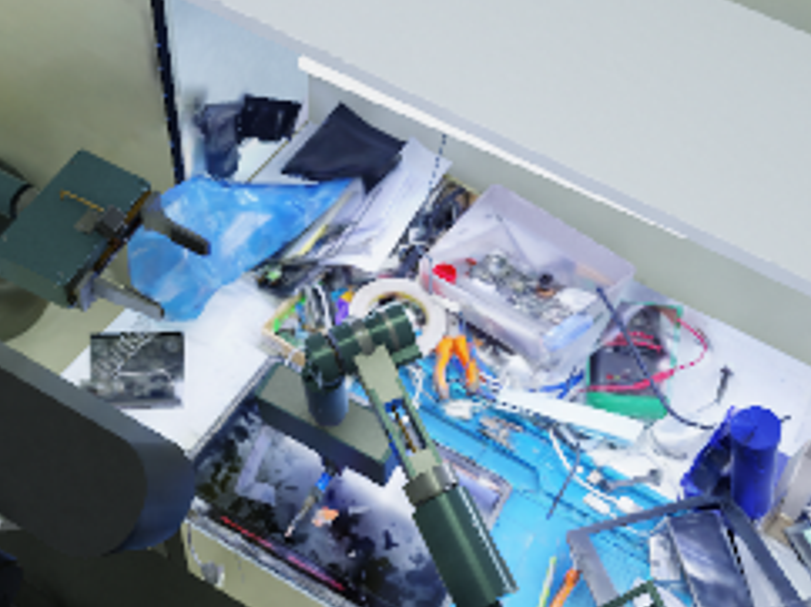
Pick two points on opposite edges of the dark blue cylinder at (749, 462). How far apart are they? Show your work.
True size ~ 8.6 cm
Edge pixels: (704, 445), (780, 474)
Apparent size = sqrt((780 - 704)**2 + (474 - 445)**2) = 81 px
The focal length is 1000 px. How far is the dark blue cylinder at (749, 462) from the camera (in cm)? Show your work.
Depth = focal length * true size / apparent size = 1000 * 8.6 / 81 = 106.2 cm
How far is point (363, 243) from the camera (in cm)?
127.8
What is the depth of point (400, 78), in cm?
90.8
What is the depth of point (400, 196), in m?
1.325
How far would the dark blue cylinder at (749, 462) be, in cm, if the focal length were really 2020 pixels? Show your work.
Depth = focal length * true size / apparent size = 2020 * 8.6 / 81 = 214.5 cm
